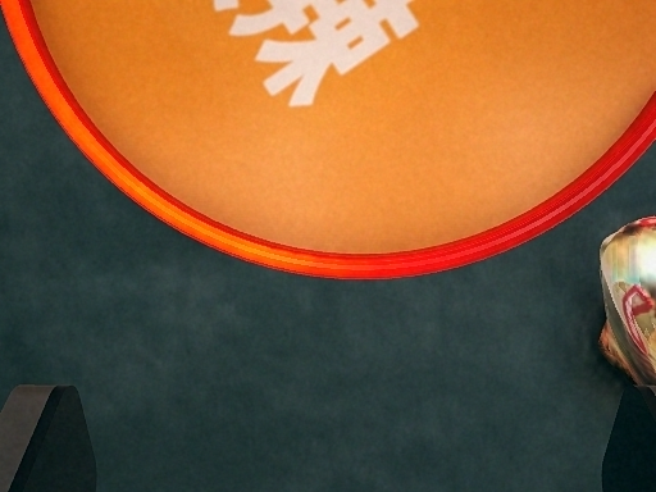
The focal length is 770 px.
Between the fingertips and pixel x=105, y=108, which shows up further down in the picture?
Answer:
the fingertips
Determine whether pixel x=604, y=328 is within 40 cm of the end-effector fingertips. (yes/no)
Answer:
yes
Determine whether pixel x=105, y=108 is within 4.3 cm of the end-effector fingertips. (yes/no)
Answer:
no
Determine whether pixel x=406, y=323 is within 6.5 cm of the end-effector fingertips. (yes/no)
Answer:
no
